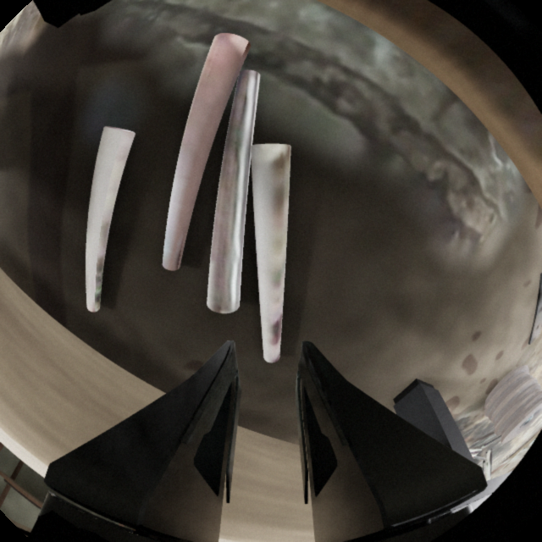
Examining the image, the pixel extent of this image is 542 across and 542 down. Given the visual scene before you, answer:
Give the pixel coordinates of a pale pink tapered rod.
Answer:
(189, 172)

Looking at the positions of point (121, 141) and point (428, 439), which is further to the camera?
point (121, 141)

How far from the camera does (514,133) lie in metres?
0.100

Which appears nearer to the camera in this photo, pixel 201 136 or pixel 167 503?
pixel 167 503

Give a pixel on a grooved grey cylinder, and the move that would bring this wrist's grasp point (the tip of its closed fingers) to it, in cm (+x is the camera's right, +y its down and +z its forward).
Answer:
[510,415], offset (34.5, 17.3, 9.5)

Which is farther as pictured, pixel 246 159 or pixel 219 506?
pixel 246 159

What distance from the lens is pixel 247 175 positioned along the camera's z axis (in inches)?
5.53

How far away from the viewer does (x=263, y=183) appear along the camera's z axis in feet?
0.436

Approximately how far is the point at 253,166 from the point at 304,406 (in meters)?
0.123

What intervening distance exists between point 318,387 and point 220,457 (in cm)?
4.5

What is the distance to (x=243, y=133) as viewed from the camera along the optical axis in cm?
12.7

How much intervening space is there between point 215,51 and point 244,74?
0.075 feet

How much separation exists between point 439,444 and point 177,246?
165mm

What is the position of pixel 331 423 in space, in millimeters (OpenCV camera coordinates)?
(13, 32, 45)

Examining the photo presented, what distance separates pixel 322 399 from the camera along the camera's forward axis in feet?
0.178

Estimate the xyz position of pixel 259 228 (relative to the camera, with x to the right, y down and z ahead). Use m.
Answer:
(-0.007, -0.026, 0.147)

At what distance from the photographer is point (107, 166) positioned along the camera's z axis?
128mm

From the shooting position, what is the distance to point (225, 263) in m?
0.153

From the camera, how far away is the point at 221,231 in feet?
0.481
